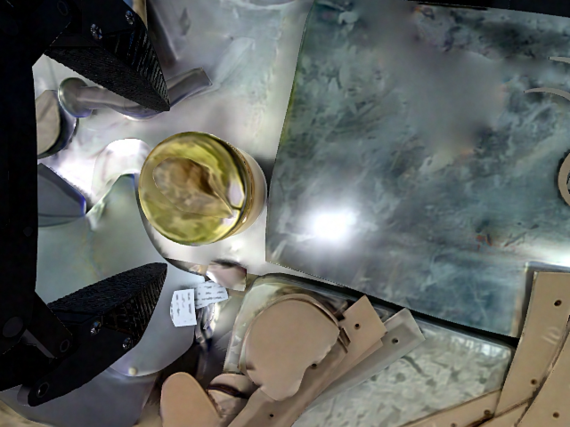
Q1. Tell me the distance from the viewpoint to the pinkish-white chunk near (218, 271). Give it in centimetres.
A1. 28.9 centimetres

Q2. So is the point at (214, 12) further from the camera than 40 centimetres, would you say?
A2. no

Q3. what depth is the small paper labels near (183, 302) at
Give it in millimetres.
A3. 288 millimetres

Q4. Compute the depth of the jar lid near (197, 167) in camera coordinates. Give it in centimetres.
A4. 20.4 centimetres

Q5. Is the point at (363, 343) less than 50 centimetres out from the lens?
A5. yes

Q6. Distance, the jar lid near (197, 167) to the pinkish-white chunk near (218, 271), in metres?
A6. 0.124 metres

